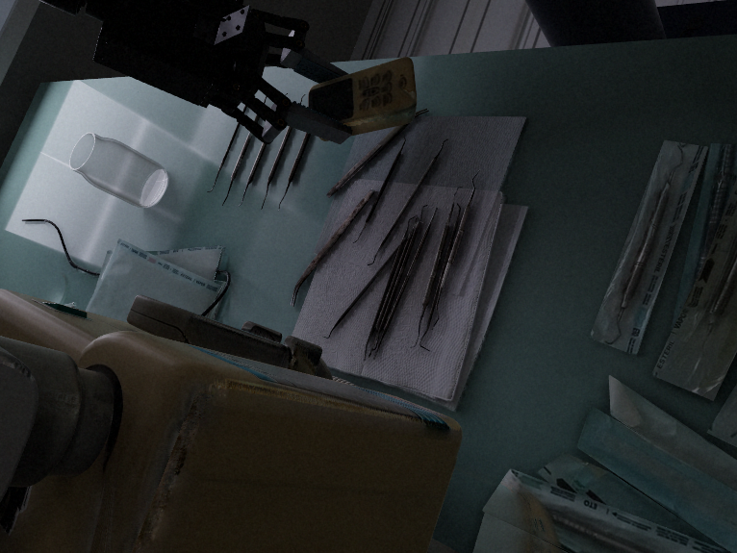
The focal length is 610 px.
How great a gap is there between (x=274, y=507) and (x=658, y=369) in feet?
1.06

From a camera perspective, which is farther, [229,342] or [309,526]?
[229,342]

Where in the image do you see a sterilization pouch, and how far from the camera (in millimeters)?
[657, 230], 511 millimeters

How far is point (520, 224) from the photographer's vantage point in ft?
1.93

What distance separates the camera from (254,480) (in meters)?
0.29

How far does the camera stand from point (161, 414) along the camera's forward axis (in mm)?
259

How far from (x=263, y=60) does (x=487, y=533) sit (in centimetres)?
43.9

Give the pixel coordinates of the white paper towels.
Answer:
(464, 318)

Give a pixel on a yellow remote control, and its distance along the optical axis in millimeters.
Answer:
[346, 104], 555 millimeters

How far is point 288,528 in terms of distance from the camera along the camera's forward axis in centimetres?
31.3

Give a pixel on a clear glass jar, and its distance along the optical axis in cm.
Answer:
(140, 173), 93.5 cm

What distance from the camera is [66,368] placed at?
0.26 metres

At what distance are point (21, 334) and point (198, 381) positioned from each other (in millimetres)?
159

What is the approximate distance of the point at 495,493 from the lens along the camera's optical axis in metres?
0.51

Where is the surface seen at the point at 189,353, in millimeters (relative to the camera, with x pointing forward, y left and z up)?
(285, 84, -36)

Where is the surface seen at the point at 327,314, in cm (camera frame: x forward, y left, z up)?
(69.2, 4.6, -4.4)

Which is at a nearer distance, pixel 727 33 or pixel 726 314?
pixel 726 314

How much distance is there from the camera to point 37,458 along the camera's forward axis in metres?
0.25

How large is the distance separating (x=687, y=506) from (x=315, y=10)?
1992mm

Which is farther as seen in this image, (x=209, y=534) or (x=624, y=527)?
(x=624, y=527)

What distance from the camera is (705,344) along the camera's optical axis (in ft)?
1.51
